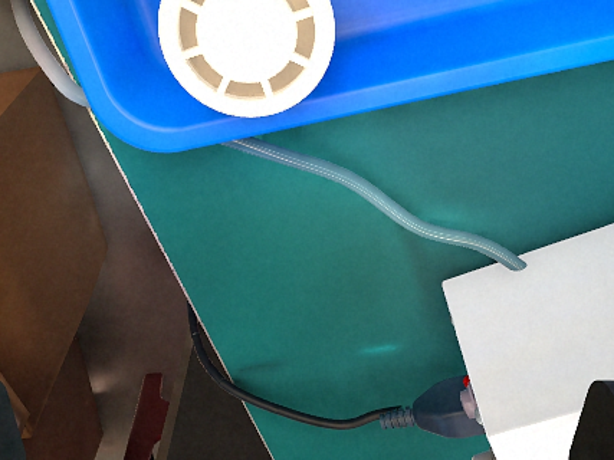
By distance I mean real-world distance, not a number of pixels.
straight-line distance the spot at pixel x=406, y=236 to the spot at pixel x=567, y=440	0.116 m
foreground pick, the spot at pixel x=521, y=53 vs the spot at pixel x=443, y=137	the spot at pixel x=521, y=53
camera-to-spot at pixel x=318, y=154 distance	0.291 m
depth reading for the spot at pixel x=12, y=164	0.861 m
